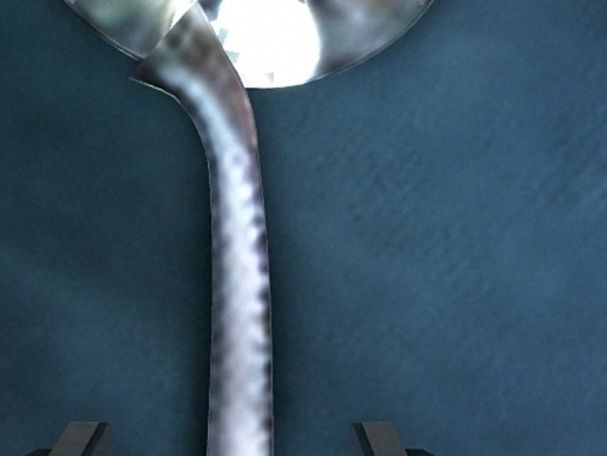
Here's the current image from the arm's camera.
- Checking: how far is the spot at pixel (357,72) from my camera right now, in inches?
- 8.3 inches
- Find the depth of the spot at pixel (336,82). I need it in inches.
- 8.3 inches
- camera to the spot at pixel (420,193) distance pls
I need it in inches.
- 8.4 inches
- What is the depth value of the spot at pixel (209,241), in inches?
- 8.4 inches
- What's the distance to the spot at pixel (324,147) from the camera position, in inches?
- 8.3 inches
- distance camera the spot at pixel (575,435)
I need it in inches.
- 8.6 inches
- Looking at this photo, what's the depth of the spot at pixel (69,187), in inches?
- 8.3 inches
